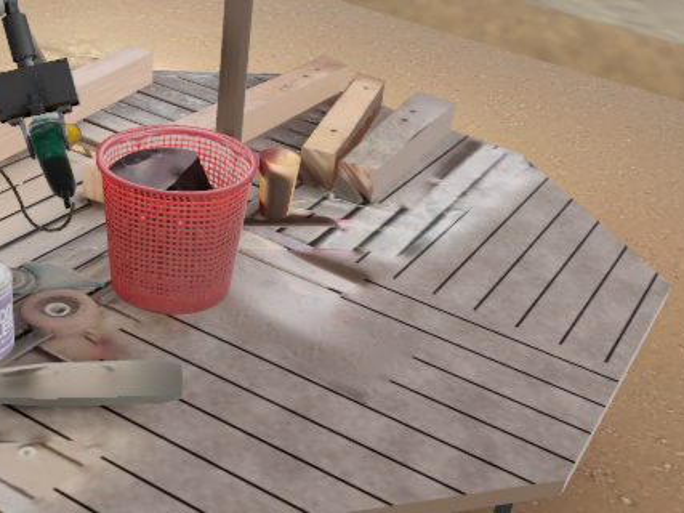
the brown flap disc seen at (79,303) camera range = 5 ft
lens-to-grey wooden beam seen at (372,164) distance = 6 ft
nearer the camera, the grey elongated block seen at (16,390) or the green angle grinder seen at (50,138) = The grey elongated block
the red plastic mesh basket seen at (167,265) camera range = 5 ft
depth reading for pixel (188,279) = 5 ft
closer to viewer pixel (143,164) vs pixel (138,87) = Pixel (143,164)
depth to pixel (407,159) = 7 ft
